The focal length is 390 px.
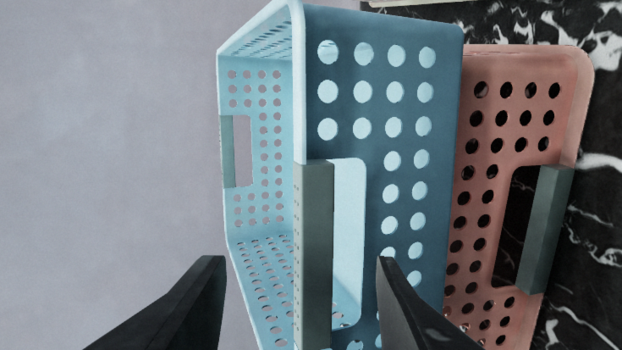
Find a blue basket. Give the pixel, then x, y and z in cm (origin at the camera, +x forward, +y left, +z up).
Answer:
[369,161], at (16.5, -2.5, 0.6)

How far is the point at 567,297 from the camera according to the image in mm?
227

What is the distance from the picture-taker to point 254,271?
36.4cm

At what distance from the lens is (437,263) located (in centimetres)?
19.2

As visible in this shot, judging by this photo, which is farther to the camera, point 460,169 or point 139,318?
point 460,169

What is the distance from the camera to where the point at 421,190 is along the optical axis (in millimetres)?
212

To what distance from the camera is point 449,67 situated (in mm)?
172

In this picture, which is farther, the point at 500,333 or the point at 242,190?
the point at 242,190

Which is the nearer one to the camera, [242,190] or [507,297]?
[507,297]

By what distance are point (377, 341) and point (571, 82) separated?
0.632ft

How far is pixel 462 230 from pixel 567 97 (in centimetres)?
9.2

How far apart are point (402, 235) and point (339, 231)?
0.501ft

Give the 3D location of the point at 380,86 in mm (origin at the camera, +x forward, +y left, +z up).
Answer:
(160, -29, 37)

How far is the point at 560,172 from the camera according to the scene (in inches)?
8.35

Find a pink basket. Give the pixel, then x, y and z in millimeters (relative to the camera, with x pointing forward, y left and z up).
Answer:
(497, 67), at (196, -94, 54)

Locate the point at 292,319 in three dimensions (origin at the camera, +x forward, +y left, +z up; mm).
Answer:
(286, 14, -106)

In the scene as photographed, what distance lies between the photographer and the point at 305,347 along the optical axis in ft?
0.527

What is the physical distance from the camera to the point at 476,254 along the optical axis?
0.747ft

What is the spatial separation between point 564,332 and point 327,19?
0.225m
